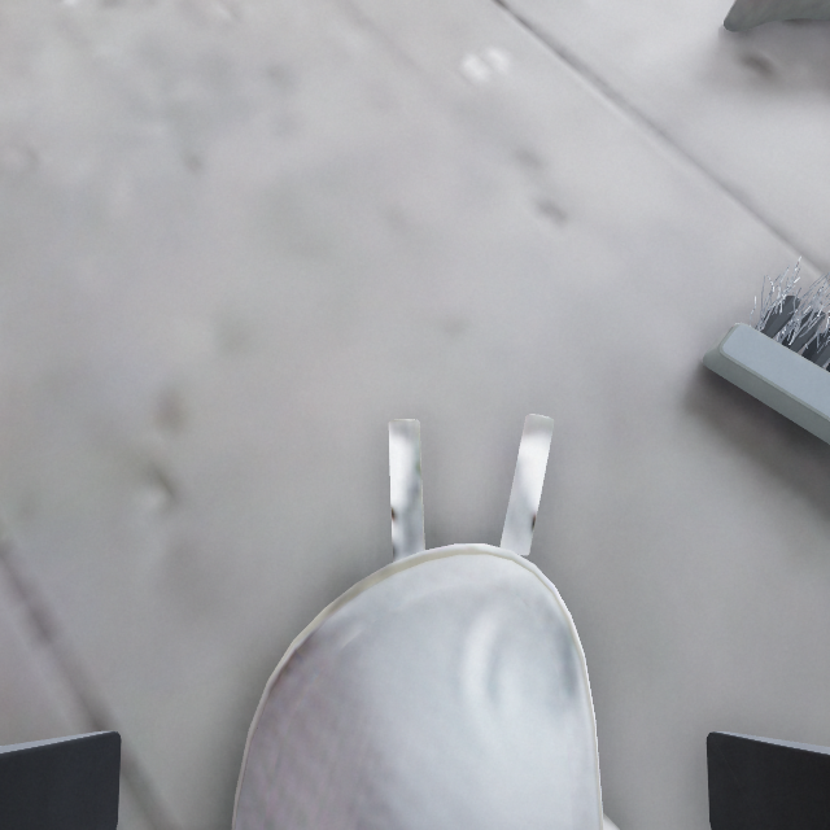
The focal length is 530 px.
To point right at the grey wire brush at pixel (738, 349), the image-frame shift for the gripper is up.
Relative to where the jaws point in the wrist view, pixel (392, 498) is 40 mm up.
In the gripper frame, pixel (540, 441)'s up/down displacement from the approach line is 50 mm up.
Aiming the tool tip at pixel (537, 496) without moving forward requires 21 mm right and 40 mm up.
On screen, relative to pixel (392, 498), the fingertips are lower.
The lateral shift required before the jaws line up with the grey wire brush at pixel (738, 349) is 66 mm right.
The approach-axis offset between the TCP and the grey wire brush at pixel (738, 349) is 25 mm.
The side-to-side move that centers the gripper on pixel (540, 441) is 21 mm right.
